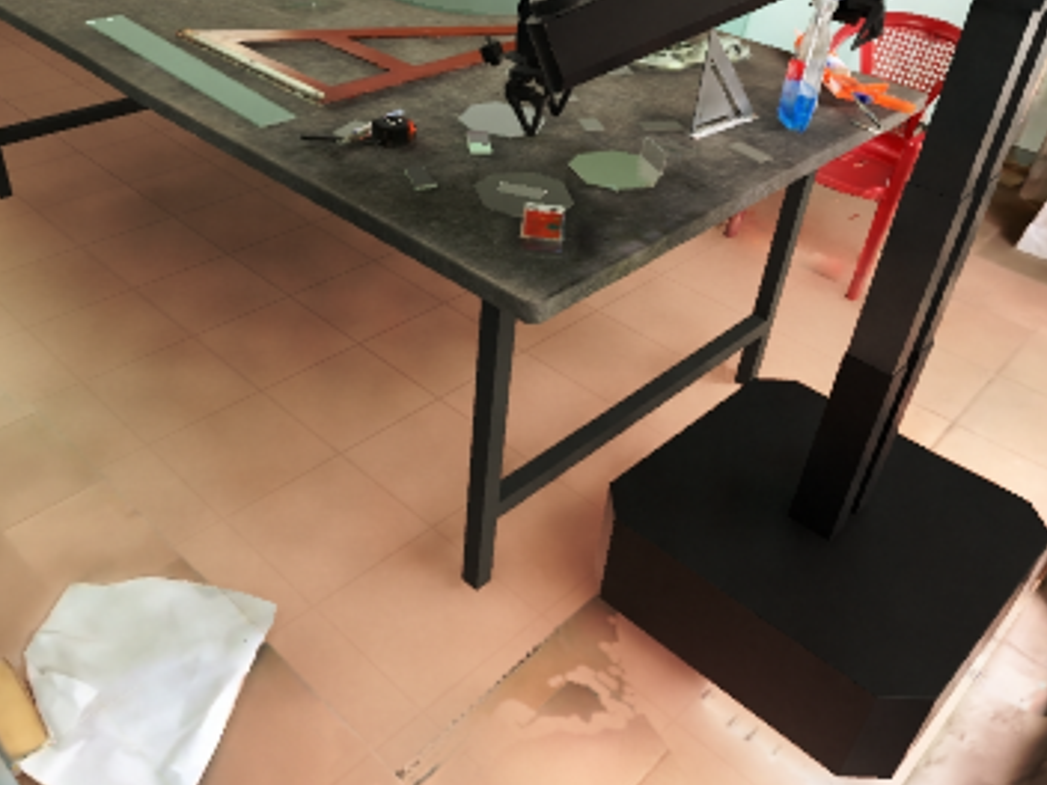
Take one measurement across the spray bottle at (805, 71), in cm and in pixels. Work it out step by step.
Real size ~ 20.8 cm
Opposite edges: (791, 130), (821, 9)
Size in the image = sqrt((821 - 791)**2 + (130 - 9)**2) = 125 px
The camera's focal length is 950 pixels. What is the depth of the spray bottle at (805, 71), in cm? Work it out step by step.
Distance = focal length * real size / size in the image = 950 * 20.8 / 125 = 158.1 cm
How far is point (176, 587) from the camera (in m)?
1.768
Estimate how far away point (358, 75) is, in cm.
184.3
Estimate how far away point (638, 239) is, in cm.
136.5
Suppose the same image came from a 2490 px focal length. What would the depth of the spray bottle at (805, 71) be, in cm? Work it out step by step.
Distance = focal length * real size / size in the image = 2490 * 20.8 / 125 = 414.3 cm
